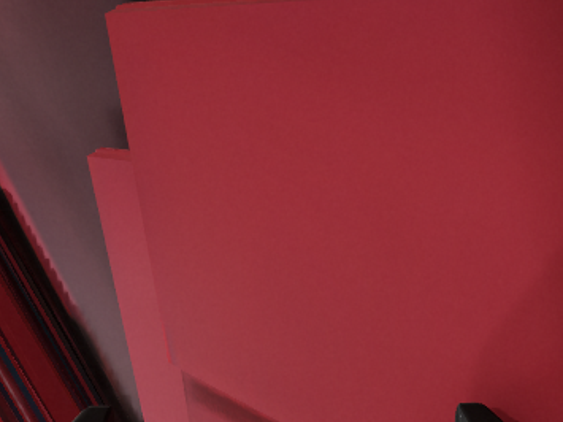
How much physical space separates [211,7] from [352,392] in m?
0.057

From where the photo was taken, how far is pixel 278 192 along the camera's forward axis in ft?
0.462

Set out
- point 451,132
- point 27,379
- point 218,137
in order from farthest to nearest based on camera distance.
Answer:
1. point 27,379
2. point 218,137
3. point 451,132

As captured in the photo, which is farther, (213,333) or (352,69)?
(213,333)

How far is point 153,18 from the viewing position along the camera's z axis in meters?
0.157

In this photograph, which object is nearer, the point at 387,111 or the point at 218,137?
the point at 387,111

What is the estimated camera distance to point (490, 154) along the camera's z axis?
104 millimetres

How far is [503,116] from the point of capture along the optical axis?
0.101m

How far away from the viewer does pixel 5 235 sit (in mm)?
333

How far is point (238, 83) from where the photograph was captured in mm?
141

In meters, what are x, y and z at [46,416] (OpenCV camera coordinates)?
(-0.073, 0.064, 0.322)

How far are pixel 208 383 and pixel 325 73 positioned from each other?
7.2cm

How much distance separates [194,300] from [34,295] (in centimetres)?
17.9

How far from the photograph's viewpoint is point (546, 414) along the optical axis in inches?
4.28

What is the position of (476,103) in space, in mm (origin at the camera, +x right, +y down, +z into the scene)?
(20, -11, 104)

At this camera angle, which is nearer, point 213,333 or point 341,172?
point 341,172

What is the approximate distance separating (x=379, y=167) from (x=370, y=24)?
0.017 m

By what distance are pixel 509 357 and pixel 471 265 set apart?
1.1cm

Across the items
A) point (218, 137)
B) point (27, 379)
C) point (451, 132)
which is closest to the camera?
point (451, 132)

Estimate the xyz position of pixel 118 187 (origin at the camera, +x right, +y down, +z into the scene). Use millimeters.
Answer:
(-33, -5, 202)

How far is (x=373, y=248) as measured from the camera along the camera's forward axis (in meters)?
0.126

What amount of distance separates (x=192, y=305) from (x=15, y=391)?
0.164 m

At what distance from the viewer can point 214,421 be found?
0.183 metres
